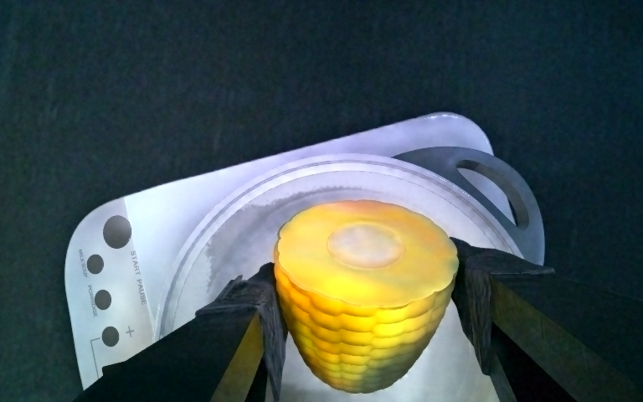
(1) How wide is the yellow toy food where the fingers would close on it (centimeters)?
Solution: About 3.4 centimeters.
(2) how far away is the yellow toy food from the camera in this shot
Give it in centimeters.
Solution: About 12.3 centimeters.
